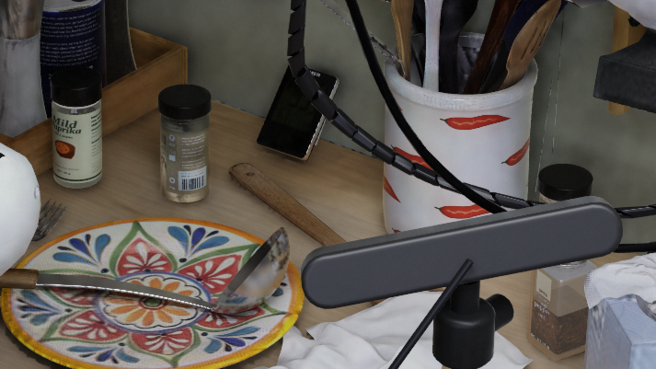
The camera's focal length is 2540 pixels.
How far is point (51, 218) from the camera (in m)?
2.400
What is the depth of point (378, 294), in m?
1.353
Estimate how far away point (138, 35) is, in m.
2.667
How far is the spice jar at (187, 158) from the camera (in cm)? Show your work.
Actual size ≈ 4.7 cm
Edges: (160, 158), (209, 158)
Size in pixels = 209 - 160 = 49 px
Depth = focal length * actual size / size in pixels = 2540 * 4.7 / 49 = 243.6 cm
